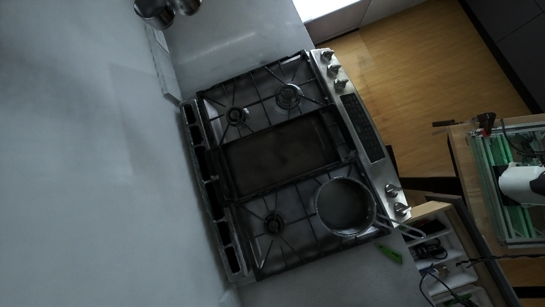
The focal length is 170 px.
- Guess how far the dark griddle at pixel (262, 163) is from the lens.
[1] 636 millimetres
[2] 2289 millimetres
[3] 1207 millimetres
- 1
- Say the depth of the open utensil drawer at pixel (473, 247).
[1] 650 millimetres
[2] 142 millimetres
[3] 304 millimetres
- 1
- I'd like to know the distance between the range grate at pixel (251, 255) and the open utensil drawer at pixel (473, 247).
[1] 840 millimetres
[2] 2406 millimetres
[3] 4073 millimetres
[4] 1422 millimetres
- 1
